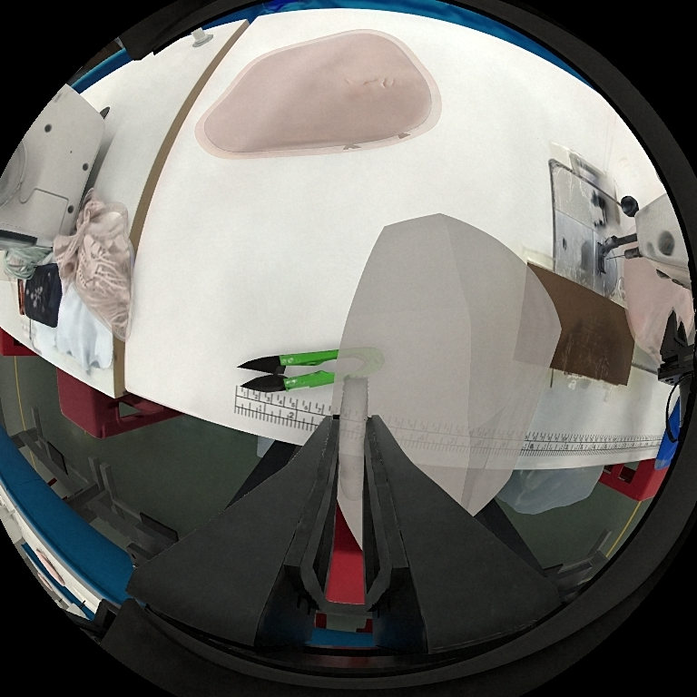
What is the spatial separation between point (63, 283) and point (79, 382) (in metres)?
0.649

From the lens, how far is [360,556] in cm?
53.7

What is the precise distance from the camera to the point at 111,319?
7.30 inches

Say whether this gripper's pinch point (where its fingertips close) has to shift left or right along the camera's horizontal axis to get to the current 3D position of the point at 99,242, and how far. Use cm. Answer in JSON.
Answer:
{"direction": "left", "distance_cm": 25.2}

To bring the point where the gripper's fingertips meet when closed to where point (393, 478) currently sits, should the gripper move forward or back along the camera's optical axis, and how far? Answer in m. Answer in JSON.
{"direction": "back", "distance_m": 0.044}

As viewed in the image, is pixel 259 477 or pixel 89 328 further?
pixel 259 477

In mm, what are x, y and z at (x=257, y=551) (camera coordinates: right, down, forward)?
(-14, 30, 30)

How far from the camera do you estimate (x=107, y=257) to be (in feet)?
0.567

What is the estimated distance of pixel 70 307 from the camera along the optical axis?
0.183 meters

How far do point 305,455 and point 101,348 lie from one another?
0.918 ft

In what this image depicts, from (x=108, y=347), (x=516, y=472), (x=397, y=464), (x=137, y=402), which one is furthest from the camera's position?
(x=137, y=402)

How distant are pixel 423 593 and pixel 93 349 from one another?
329 millimetres

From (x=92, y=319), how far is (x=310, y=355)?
0.803ft

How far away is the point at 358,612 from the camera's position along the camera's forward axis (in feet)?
2.614

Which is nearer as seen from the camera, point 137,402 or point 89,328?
point 89,328

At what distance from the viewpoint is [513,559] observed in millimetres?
26

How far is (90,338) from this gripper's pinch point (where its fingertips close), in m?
0.296

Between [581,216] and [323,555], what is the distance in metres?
0.320

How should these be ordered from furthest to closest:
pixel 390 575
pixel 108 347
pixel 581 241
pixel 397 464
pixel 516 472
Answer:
pixel 516 472 → pixel 108 347 → pixel 581 241 → pixel 397 464 → pixel 390 575

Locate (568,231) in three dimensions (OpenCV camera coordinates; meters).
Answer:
(0.202, -0.107, 0.170)

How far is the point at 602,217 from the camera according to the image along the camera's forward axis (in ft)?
0.541

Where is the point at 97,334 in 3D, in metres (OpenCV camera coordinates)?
(-0.262, -0.015, 0.191)

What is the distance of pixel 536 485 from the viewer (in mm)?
485

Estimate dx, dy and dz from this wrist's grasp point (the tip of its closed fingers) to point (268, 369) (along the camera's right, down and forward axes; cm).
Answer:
(-6.0, -1.4, 9.4)

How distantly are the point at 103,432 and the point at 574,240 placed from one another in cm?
111.9

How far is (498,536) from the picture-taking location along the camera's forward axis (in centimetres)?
33.7

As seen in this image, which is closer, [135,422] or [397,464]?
[397,464]
